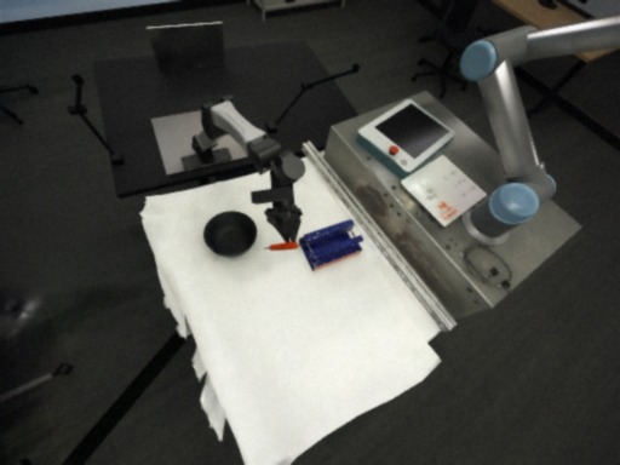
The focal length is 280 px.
| direct distance the black bowl at <222, 237>–the dark rectangular panel at <190, 46> | 1036 mm |
| depth of the white sign at <461, 194> | 911 mm |
| the control pendant at <417, 139> rearward offset from the black cable at <506, 285> | 191 mm |
